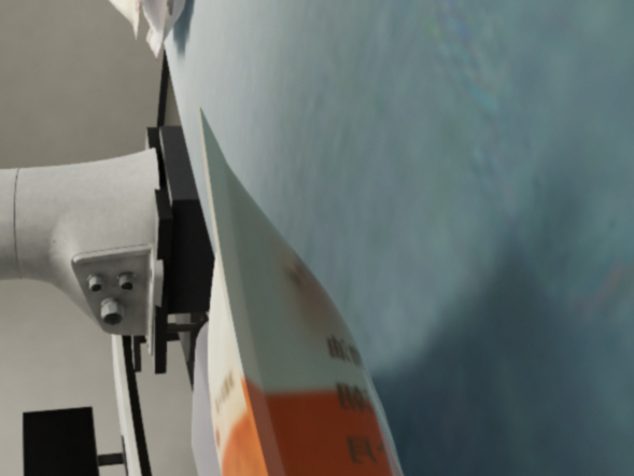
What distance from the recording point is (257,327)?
0.091 m

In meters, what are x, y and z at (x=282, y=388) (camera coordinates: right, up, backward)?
(-0.005, -0.020, -0.088)

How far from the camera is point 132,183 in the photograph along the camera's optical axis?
62.8cm

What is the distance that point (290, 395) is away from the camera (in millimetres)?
89

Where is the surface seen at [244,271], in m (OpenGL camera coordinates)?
(-0.010, -0.005, -0.094)

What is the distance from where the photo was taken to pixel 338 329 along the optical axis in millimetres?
109

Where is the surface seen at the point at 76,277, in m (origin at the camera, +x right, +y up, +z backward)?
(-0.233, -0.033, -0.626)

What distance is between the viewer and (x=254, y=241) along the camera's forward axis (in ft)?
0.328

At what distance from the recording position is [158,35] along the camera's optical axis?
20.39 inches

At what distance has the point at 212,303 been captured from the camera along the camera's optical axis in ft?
0.349

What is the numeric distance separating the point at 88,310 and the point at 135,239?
109mm

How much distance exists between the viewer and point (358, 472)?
9.2 centimetres

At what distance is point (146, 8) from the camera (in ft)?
1.723
